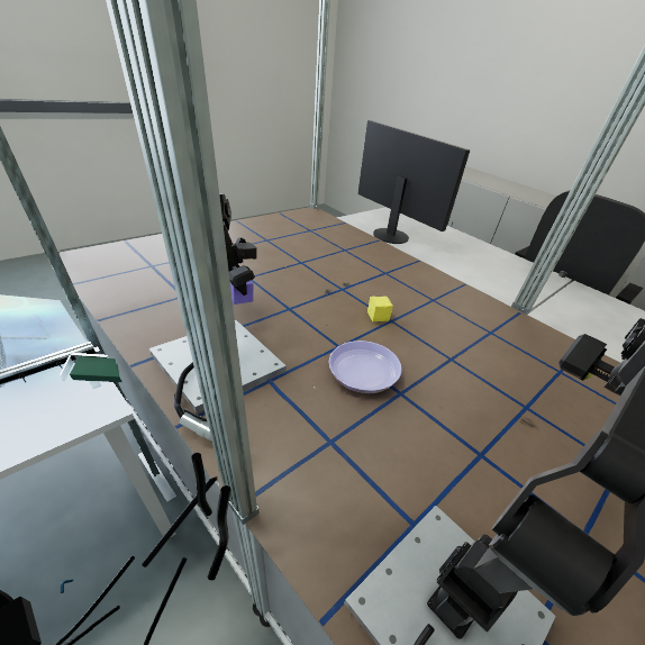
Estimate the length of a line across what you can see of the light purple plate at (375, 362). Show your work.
Physical span: about 19.6 cm
Edge pixels: (329, 366), (401, 366)
Span in the image = 401 - 329 = 72 px
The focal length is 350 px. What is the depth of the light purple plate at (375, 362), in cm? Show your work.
Depth = focal length * physical span / span in the image = 350 * 19.6 / 72 = 95.3 cm
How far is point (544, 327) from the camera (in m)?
1.26
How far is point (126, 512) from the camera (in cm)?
141.0
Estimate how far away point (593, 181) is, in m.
1.02
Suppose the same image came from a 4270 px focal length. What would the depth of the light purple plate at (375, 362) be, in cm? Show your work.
Depth = focal length * physical span / span in the image = 4270 * 19.6 / 72 = 1162.4 cm
